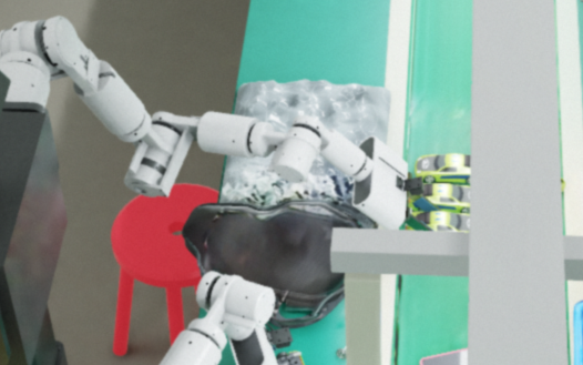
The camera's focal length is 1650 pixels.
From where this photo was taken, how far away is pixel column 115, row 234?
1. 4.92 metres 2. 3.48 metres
2

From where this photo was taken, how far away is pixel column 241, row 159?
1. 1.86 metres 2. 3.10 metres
2

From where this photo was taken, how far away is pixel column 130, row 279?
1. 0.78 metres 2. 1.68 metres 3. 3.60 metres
3

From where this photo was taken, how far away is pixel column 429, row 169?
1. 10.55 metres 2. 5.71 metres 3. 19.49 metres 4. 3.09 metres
4

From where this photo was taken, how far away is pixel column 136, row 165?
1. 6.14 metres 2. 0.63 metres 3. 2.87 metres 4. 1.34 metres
3

